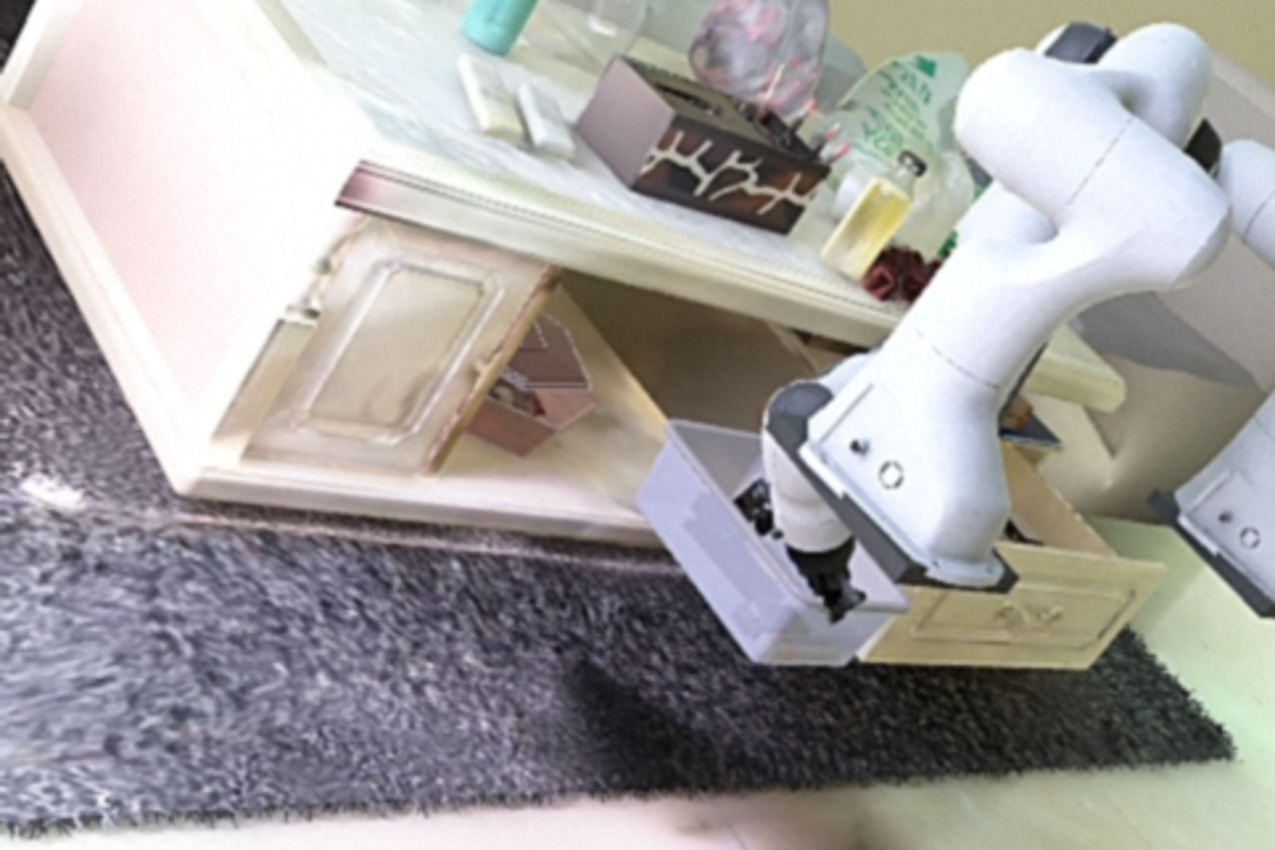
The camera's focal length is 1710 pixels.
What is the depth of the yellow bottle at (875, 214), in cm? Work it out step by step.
Real size ≈ 14.7 cm
Opposite edges: (835, 271), (907, 170)
Apparent size = √((907 − 835)² + (271 − 170)²) = 124 px
Distance from the camera = focal length × real size ÷ apparent size = 1710 × 14.7 ÷ 124 = 202.7 cm
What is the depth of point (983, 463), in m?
1.46
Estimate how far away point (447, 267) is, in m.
1.66
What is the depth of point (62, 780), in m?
1.29
